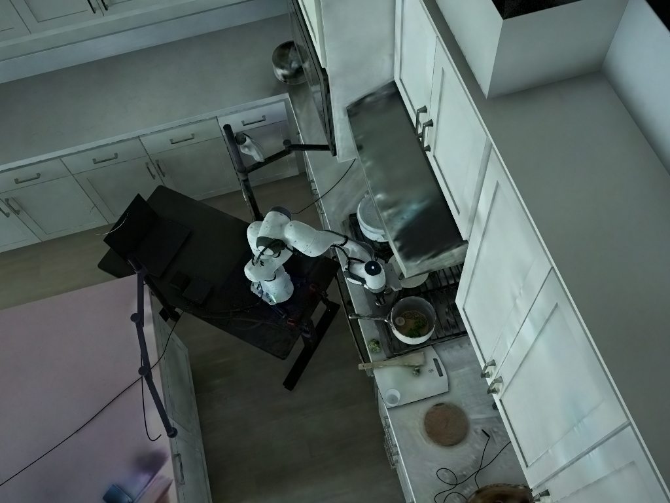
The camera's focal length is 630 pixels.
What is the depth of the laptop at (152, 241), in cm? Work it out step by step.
Physical span ≈ 35.2 cm
Endpoints: (119, 218), (174, 257)
Apparent span = sqrt((174 - 119)^2 + (257 - 218)^2) = 67 px
Depth = focal length * physical span / apparent span = 630 * 35.2 / 67 = 331.0 cm
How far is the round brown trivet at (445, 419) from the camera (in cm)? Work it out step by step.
Physical span ≈ 18.4 cm
Endpoints: (445, 402), (445, 446)
Apparent span = 446 - 402 = 44 px
Depth = focal length * physical span / apparent span = 630 * 18.4 / 44 = 263.5 cm
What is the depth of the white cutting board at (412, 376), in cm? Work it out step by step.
Physical span ≈ 31.2 cm
Endpoints: (378, 388), (444, 367)
Apparent span = sqrt((444 - 378)^2 + (388 - 367)^2) = 69 px
Depth = focal length * physical span / apparent span = 630 * 31.2 / 69 = 284.9 cm
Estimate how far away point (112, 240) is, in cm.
329.8
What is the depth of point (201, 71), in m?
3.798
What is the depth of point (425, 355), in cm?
284.1
